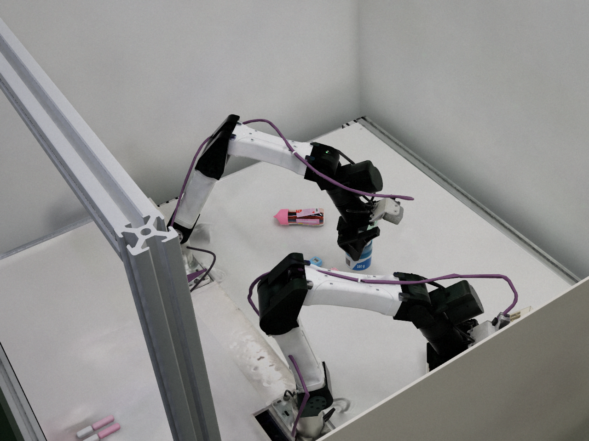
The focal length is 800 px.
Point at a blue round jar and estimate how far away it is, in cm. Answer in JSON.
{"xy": [358, 266], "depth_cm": 190.9}
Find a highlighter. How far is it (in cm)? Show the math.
Location: (82, 434)
Edge pixels: (77, 436), (113, 417)
Span in the image = √((113 - 77)² + (436 - 417)²) = 41 px
Actual span ≈ 8.4 cm
Distance from the camera = focal length · actual span / span in the image = 800 · 8.4 / 41 = 163.9 cm
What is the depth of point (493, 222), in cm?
217.4
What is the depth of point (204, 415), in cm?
78.3
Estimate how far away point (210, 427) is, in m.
0.800
